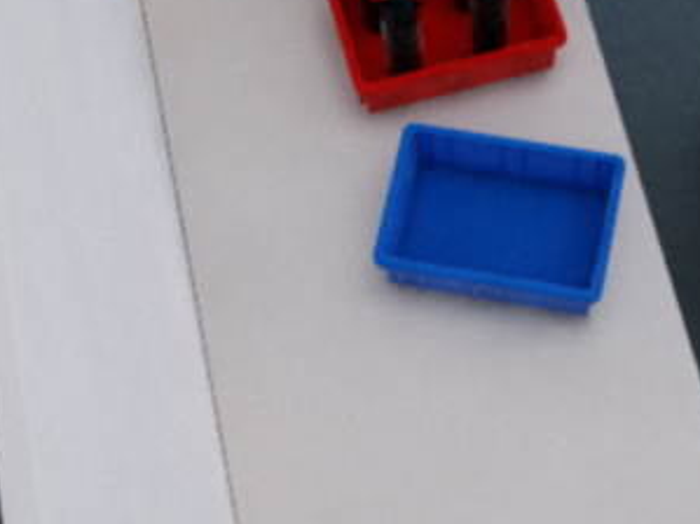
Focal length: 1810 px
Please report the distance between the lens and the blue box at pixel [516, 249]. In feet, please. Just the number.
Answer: 6.5
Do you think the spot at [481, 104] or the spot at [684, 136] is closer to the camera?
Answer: spot at [481, 104]
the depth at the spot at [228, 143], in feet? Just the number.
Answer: 6.8
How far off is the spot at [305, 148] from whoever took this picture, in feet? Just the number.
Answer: 6.8
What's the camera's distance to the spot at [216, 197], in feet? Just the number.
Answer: 6.7
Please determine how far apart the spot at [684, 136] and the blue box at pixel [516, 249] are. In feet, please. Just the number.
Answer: 3.2
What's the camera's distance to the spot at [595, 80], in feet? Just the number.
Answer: 6.8
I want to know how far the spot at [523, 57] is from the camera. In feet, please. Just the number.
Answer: 6.6
